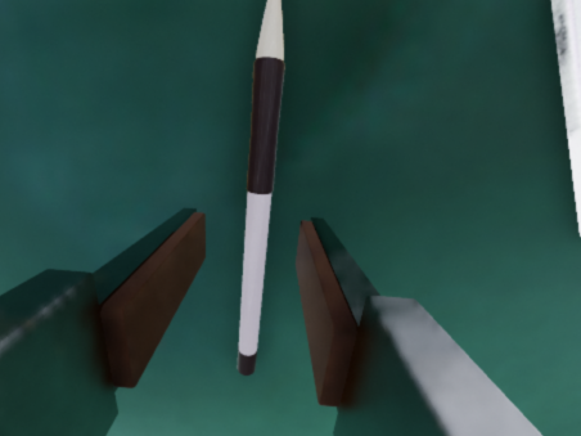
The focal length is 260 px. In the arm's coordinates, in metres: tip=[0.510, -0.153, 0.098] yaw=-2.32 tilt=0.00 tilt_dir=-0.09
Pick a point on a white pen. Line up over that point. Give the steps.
White pen: at (266, 95)
Going straight down, the gripper lands at: (253, 228)
Offset right in the image ≈ 0.002 m
Offset up in the image ≈ 0.040 m
Image right, in the arm's axes = (cos(yaw), sin(yaw)) = (cos(-2.32), sin(-2.32)) = (-0.681, -0.732)
Image up, in the arm's axes = (-sin(yaw), cos(yaw)) = (0.732, -0.681)
Move = offset right * image right + offset up * image up = 0.002 * (-0.681, -0.732) + 0.040 * (0.732, -0.681) = (0.028, -0.029) m
New position = tip + move = (0.510, -0.153) + (0.028, -0.029) = (0.538, -0.182) m
Distance to move = sqrt(0.028^2 + (-0.029)^2) = 0.040 m
Lined up before moving (within 0.02 m)? 0.040 >= 0.02, so no
